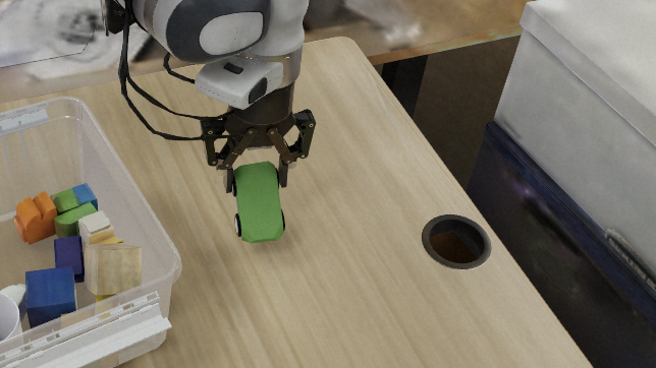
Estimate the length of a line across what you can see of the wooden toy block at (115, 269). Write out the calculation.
Physical size ≈ 6.7 cm
Endpoints: (84, 269), (141, 269)
Size in pixels = 141 - 84 = 57 px
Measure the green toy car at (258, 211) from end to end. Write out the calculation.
Physical size ≈ 9.7 cm
Endpoints: (252, 163), (262, 241)
Size in pixels = √((262 - 252)² + (241 - 163)²) = 79 px
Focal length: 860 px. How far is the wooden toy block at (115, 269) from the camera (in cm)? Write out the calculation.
Depth = focal length × physical size / size in pixels = 860 × 6.7 / 57 = 101.1 cm
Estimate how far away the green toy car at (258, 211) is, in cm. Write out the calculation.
Depth = focal length × physical size / size in pixels = 860 × 9.7 / 79 = 105.6 cm
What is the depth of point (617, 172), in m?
1.285
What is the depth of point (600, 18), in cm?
134.4
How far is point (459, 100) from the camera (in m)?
2.699
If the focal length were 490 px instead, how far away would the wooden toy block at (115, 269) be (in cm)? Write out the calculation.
Depth = focal length × physical size / size in pixels = 490 × 6.7 / 57 = 57.6 cm
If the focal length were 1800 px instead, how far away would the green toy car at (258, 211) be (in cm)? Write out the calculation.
Depth = focal length × physical size / size in pixels = 1800 × 9.7 / 79 = 221.0 cm
